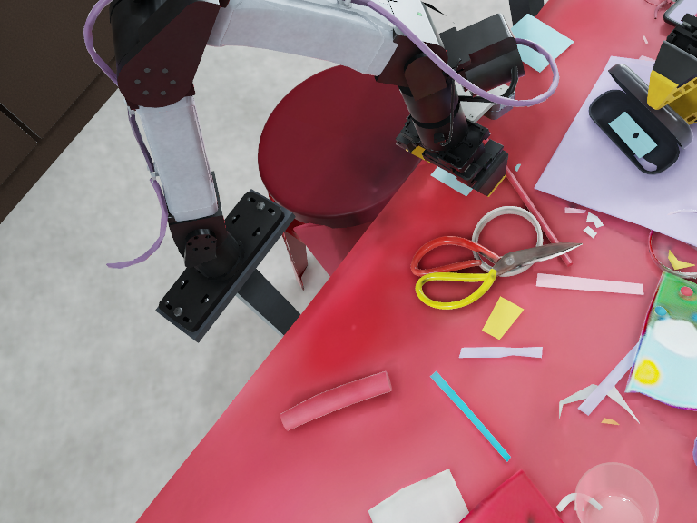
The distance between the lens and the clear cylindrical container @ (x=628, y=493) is 29 inches.
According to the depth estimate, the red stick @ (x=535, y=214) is 35 inches from the camera.
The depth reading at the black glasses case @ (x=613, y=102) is 37 inches.
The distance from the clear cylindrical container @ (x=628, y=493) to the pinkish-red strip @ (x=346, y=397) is 12 inches.
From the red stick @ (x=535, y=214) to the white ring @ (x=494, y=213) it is 2 inches.
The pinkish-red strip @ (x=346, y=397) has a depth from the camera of 34 inches.
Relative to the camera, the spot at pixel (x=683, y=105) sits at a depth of 34 inches.
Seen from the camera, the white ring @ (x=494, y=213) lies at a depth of 36 inches.
